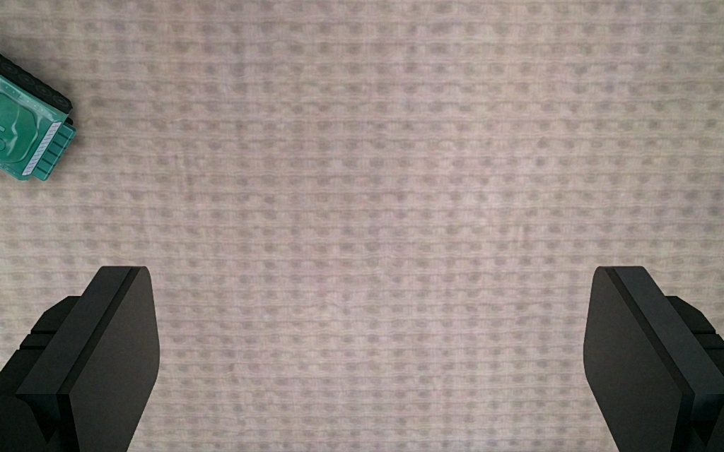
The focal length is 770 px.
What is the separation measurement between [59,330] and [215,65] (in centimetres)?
21.6

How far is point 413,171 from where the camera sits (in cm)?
32.6

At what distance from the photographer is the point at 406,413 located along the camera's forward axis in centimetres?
37.9

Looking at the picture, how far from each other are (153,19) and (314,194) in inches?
3.76

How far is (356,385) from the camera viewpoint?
14.64 inches

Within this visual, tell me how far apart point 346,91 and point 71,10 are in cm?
11.1

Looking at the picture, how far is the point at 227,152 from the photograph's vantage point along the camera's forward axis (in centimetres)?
32.3

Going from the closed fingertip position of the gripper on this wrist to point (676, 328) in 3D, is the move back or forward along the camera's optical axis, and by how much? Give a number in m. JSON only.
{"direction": "back", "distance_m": 0.027}

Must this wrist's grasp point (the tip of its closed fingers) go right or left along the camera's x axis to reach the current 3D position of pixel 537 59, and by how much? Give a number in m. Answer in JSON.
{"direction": "right", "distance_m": 0.068}

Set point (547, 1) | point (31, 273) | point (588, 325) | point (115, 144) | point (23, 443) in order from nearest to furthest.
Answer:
point (23, 443)
point (588, 325)
point (547, 1)
point (115, 144)
point (31, 273)

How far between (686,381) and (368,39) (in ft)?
0.752

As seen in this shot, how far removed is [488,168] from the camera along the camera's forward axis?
326 millimetres

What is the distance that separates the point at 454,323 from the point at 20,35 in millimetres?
221

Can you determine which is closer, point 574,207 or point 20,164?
point 20,164

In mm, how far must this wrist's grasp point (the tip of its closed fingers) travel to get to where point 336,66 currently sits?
190

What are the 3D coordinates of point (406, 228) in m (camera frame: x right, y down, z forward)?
(0.020, 0.001, 0.338)

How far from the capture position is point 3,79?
28.9cm

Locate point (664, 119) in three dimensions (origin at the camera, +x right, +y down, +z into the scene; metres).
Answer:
(0.125, -0.044, 0.317)

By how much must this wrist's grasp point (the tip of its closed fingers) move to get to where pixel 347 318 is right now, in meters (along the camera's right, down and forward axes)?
(-0.008, 0.029, 0.222)

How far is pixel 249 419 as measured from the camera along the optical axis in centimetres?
38.0

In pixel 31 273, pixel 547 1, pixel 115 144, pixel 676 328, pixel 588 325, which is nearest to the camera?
pixel 676 328

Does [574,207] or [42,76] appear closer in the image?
[42,76]

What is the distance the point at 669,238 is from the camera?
1.117 feet

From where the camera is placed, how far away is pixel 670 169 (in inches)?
12.87

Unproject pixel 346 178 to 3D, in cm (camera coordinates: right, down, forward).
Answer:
(-0.6, -2.0, 32.8)

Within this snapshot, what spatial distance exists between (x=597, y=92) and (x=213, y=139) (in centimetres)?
15.8

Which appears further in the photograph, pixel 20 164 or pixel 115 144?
pixel 115 144
